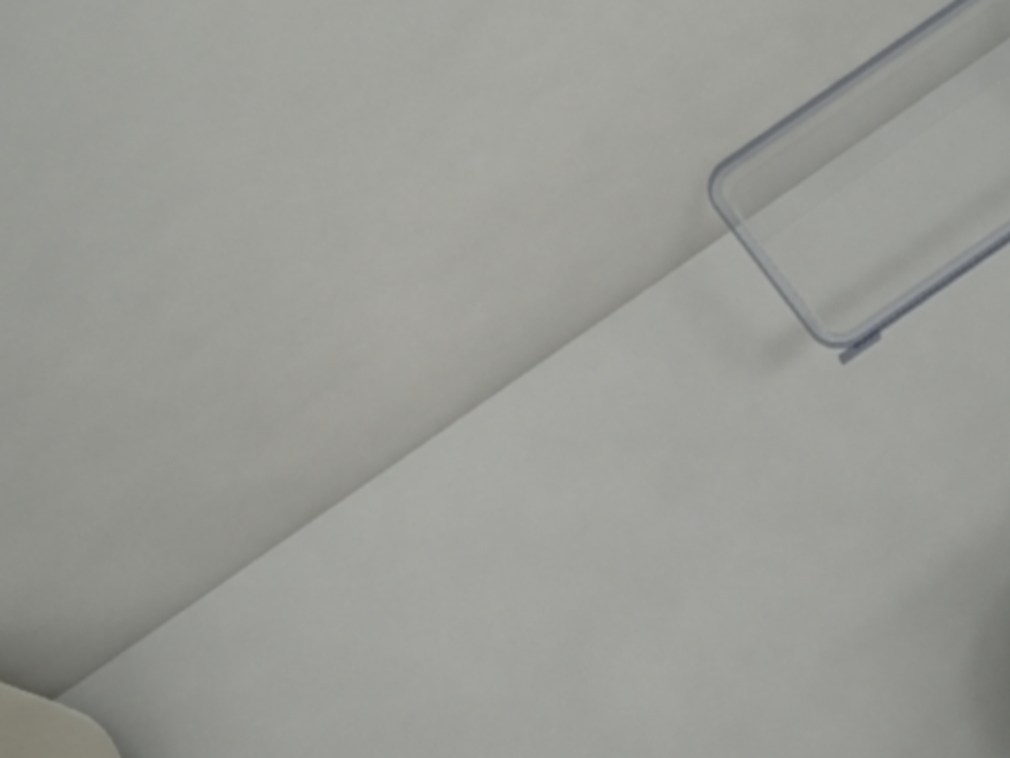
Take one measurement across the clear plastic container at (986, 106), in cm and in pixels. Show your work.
Physical size ≈ 11.6 cm
Opposite edges: (864, 63), (1000, 260)
Size in the image = √((1000 - 864)² + (260 - 63)²) = 239 px
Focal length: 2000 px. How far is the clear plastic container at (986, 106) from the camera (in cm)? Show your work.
Distance from the camera = focal length · physical size / size in the image = 2000 · 11.6 / 239 = 97.1 cm
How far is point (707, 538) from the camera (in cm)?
97.8
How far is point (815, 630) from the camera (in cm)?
95.2
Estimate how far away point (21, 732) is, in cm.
88.7
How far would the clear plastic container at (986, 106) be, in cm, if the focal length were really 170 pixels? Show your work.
Distance from the camera = focal length · physical size / size in the image = 170 · 11.6 / 239 = 8.3 cm
